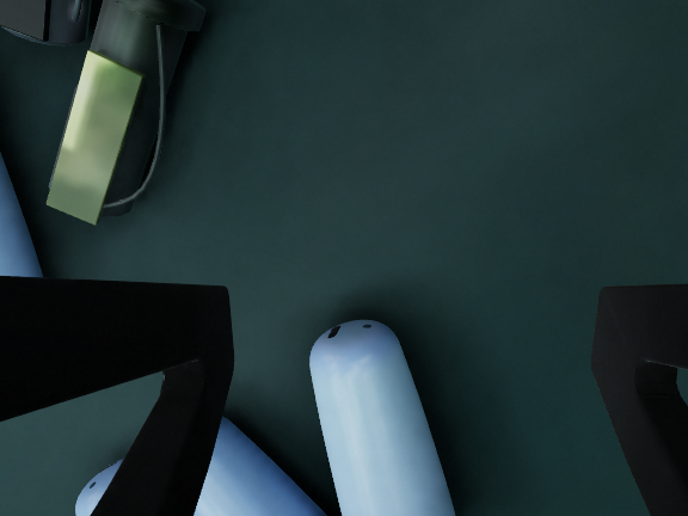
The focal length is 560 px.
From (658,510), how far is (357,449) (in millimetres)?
119

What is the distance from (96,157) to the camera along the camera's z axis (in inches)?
6.82

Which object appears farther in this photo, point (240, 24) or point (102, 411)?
point (102, 411)

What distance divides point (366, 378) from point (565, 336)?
0.073m

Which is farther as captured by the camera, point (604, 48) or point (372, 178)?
point (372, 178)

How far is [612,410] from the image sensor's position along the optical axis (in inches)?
3.17

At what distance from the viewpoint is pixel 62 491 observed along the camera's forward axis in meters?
0.258

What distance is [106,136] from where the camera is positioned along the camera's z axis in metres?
0.170

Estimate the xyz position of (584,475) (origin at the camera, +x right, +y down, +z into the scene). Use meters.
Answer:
(0.091, 0.083, 0.206)

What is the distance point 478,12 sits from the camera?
163 mm

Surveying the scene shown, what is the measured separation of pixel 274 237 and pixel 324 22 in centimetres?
7.3

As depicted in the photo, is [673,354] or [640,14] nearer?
[673,354]

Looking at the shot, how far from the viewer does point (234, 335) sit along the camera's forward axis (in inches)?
8.45

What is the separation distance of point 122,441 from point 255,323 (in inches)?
3.40

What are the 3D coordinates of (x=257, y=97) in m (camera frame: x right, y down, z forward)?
(-0.028, -0.052, 0.184)

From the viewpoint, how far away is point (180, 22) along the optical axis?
6.33 inches

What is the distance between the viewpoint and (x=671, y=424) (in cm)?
6.9

